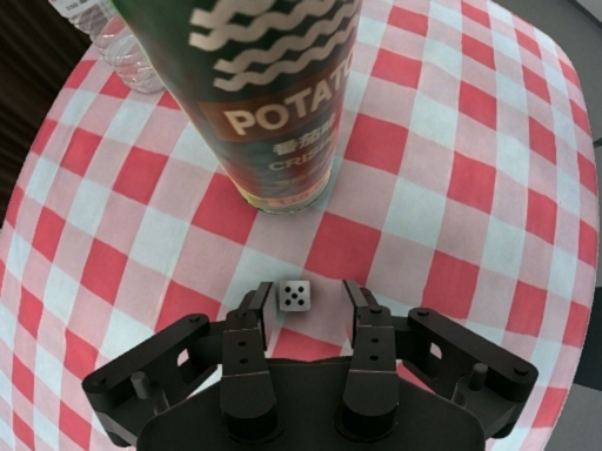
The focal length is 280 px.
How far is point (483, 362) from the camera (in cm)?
6.5
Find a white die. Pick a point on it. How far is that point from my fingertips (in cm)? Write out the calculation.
Where the fingertips would meet: pixel (308, 301), depth ≈ 14.8 cm
White die: pixel (300, 298), depth ≈ 15.8 cm
Ahead = object depth − fingertip depth = 15.8 − 14.8 = 1.0 cm
Right of the fingertips ≈ -0.4 cm
Down from the fingertips ≈ 0.1 cm
Total distance = √(ahead² + right² + down²) = √(1.0² + (-0.4)² + 0.1²) = 1.1 cm
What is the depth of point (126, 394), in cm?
6.2
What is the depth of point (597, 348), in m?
0.20
